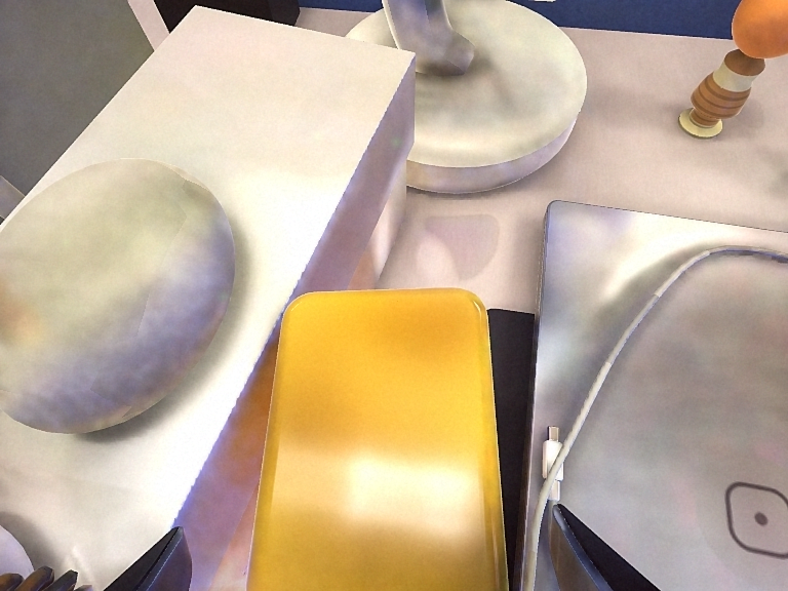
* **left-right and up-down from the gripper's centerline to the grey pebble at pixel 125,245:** left by 2.5 inches, up by 2.1 inches
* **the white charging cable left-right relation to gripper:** right
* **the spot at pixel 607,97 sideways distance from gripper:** right by 7.2 inches
